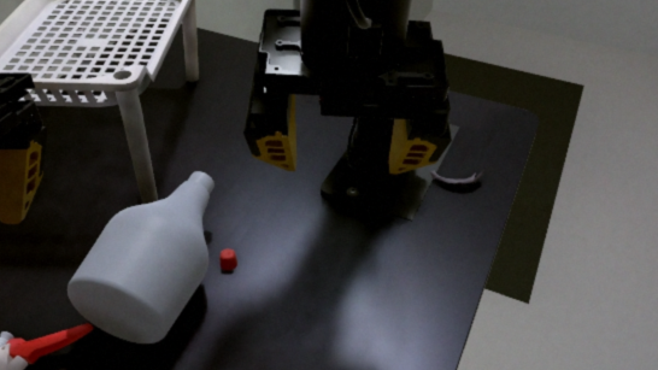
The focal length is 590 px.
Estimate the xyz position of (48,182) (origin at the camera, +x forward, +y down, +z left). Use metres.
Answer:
(0.628, -0.003, 0.298)

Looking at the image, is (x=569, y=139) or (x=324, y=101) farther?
(x=569, y=139)

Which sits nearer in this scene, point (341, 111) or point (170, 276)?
point (341, 111)

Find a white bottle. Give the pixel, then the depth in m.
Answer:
[156, 269], 0.445 m

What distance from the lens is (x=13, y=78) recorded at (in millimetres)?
371

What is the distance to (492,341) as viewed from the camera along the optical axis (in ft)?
4.35

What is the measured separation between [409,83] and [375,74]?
0.064 feet

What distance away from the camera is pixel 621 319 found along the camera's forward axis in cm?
137.6

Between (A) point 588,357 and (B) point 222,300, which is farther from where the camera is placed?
(A) point 588,357

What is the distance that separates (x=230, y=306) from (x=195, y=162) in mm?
207

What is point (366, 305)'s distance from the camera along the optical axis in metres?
0.51

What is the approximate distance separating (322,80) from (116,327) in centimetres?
28.8

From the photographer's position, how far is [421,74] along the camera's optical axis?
31.1 cm

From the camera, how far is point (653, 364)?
1288 millimetres

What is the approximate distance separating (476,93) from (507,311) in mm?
959

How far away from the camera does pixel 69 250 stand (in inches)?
21.90

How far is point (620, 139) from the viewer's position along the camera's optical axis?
1914 millimetres

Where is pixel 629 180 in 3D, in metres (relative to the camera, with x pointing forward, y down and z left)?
(1.758, -0.015, -0.903)
